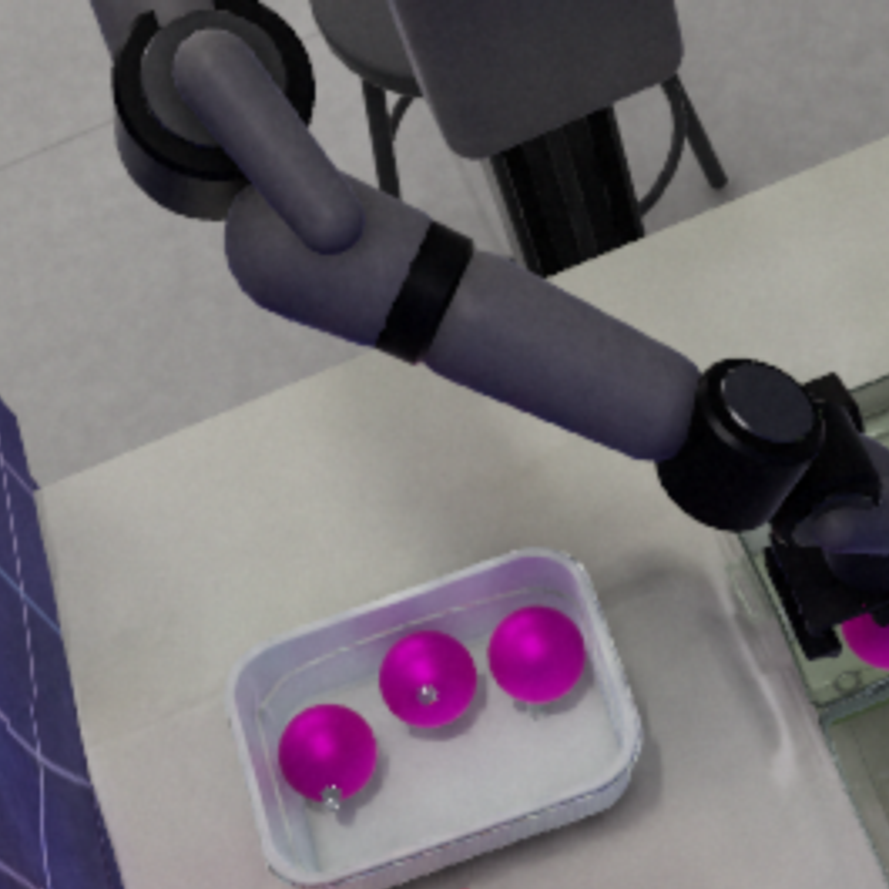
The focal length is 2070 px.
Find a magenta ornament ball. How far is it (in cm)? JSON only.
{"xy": [521, 665], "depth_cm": 120.3}
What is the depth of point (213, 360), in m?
2.354
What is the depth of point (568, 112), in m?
1.348
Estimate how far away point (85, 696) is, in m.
1.308
